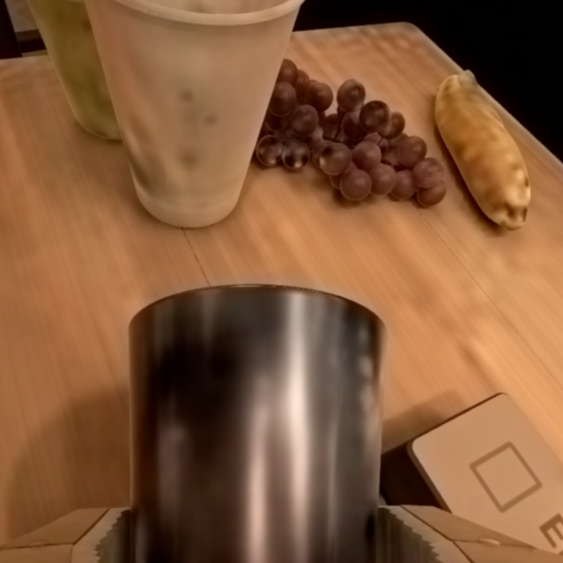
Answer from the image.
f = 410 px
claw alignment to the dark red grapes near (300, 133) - 33 millimeters right; 202 millimeters up
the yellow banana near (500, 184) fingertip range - 257 millimeters
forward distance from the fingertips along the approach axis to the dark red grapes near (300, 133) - 112 millimeters
